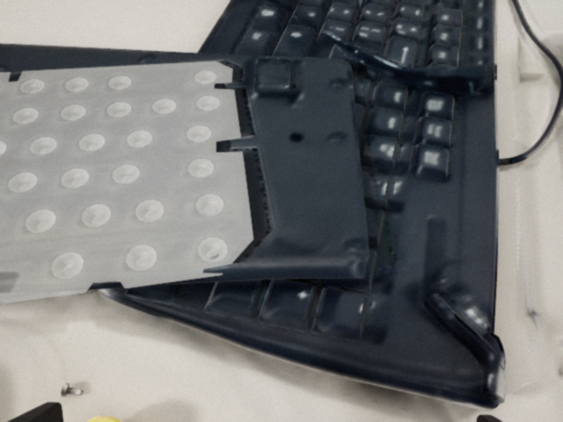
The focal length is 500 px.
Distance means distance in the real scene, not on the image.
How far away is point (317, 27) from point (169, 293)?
0.180 metres

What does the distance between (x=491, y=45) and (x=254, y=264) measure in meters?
0.207

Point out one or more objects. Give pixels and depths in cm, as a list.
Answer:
- translucent keyboard membrane (118, 217): 17.9 cm

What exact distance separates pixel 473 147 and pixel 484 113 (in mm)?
26

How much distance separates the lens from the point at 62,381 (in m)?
0.169

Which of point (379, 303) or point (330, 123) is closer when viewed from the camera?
point (379, 303)

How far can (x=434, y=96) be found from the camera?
24.6 cm

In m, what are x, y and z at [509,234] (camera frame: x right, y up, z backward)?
(0.102, -0.010, -0.223)

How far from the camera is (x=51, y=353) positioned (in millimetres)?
174

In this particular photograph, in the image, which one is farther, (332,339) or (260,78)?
(260,78)

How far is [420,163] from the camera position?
0.713 ft

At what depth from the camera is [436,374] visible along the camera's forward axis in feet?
0.541

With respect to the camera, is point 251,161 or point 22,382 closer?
point 22,382

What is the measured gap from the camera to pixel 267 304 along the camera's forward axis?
6.72 inches

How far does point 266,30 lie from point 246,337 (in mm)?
179

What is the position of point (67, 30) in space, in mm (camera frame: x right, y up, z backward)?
(-123, 104, -286)

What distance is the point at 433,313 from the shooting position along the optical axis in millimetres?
176

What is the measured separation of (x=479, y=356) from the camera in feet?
0.548
